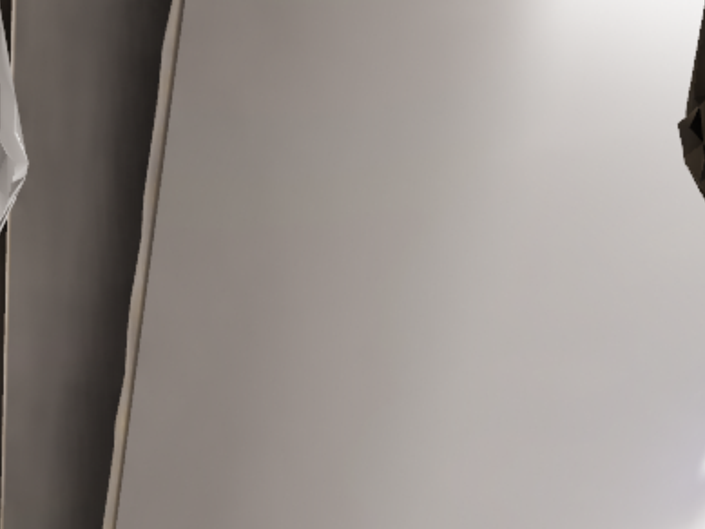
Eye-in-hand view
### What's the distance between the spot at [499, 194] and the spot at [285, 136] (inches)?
1.3 inches

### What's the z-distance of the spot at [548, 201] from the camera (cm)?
15.7 centimeters

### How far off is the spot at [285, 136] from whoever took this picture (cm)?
12.8 centimeters

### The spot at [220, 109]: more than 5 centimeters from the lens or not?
yes

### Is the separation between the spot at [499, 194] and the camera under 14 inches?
yes

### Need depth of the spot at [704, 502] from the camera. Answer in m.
0.243 meters

